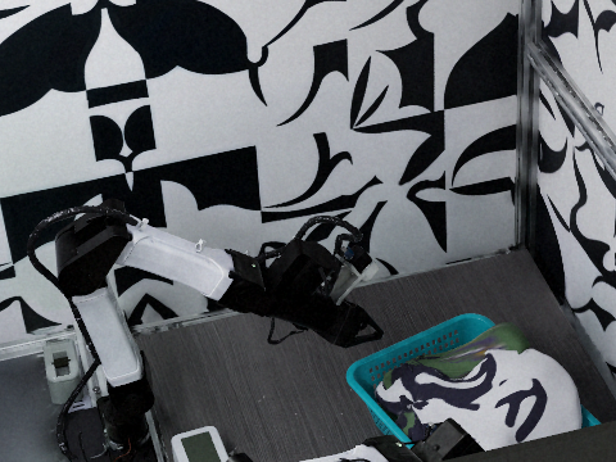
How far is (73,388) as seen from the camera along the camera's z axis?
8.842ft

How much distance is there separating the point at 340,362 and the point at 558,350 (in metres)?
0.359

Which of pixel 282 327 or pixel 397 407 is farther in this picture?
pixel 282 327

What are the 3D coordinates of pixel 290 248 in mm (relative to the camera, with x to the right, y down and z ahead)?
(-26, 26, 2472)

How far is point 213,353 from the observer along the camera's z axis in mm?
2791

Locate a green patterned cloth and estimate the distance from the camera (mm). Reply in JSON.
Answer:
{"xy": [510, 339], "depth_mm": 2559}

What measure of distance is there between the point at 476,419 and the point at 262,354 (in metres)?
0.458

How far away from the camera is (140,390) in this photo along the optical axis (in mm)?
2529

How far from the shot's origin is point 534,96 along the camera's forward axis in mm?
2803

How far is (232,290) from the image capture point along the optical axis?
244.5 centimetres

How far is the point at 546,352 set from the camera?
2.741 metres

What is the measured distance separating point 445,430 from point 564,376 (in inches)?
16.60

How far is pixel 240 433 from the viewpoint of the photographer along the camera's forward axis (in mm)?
2638

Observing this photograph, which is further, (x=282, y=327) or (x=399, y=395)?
(x=282, y=327)

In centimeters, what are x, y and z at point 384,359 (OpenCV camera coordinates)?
(12.0, 20.2, 260.9)

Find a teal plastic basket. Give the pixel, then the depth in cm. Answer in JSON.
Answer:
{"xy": [361, 372], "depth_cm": 259.4}

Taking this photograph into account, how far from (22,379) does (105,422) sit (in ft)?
0.799

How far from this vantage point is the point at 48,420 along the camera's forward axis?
2685mm
